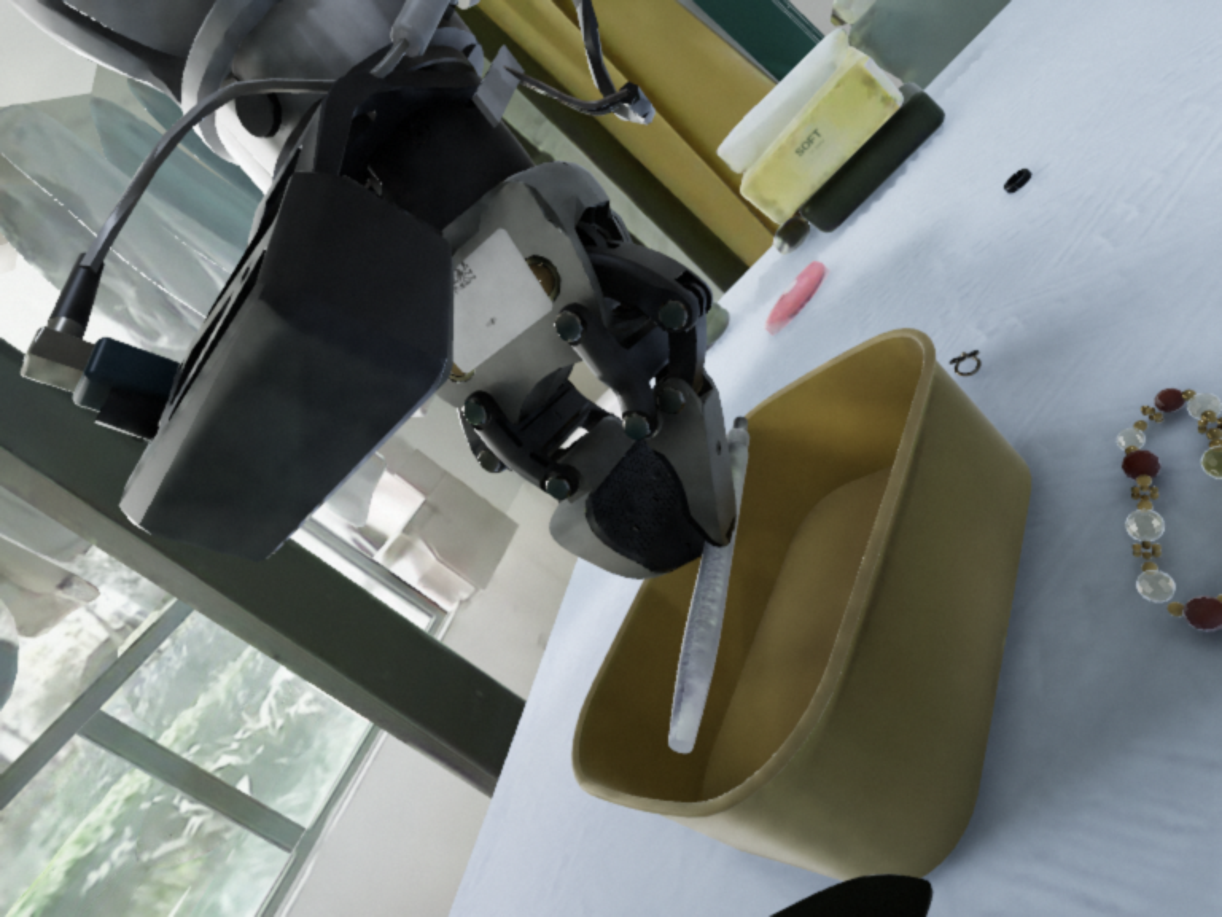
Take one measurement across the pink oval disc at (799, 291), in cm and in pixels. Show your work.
Physical size ≈ 6.1 cm
Edges: (768, 331), (822, 263)
Apparent size = √((822 − 768)² + (331 − 263)²) = 87 px
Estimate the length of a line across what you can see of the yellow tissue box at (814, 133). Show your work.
Physical size ≈ 8.4 cm
Edges: (771, 90), (844, 163)
Apparent size = √((844 − 771)² + (163 − 90)²) = 103 px
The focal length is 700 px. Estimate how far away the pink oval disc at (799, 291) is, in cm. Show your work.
Depth = focal length × physical size ÷ apparent size = 700 × 6.1 ÷ 87 = 49.1 cm
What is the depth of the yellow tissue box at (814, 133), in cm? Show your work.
Depth = focal length × physical size ÷ apparent size = 700 × 8.4 ÷ 103 = 57.1 cm
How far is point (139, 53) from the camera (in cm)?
20.3
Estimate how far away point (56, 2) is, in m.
0.191
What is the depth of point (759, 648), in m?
0.275
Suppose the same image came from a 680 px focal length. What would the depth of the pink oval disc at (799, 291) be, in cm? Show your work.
Depth = focal length × physical size ÷ apparent size = 680 × 6.1 ÷ 87 = 47.7 cm
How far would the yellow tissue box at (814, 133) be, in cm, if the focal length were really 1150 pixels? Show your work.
Depth = focal length × physical size ÷ apparent size = 1150 × 8.4 ÷ 103 = 93.8 cm
